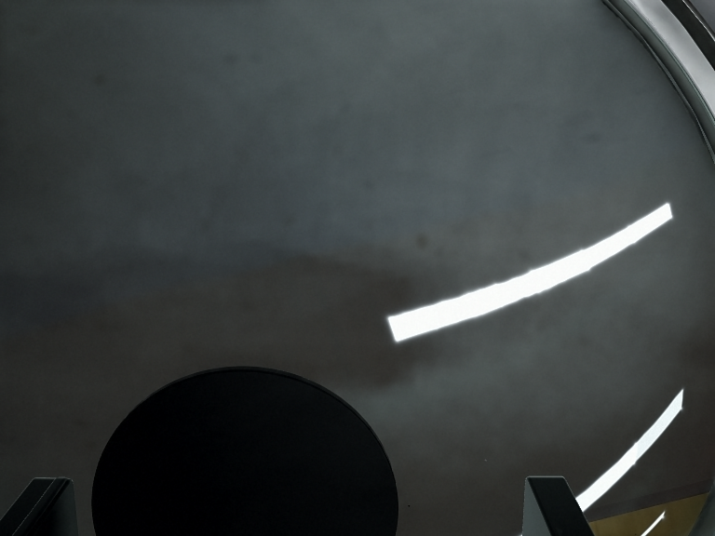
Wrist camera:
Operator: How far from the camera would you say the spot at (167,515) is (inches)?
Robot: Roughly 5.8in.
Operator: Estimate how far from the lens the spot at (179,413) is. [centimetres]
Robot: Close to 14.2cm.
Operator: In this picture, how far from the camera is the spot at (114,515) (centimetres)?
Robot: Depth: 14.7cm.
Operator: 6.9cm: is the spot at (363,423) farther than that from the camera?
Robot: Yes
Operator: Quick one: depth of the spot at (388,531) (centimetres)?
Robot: 15.0cm.
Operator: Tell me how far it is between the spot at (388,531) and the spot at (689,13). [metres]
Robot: Just about 0.131m.
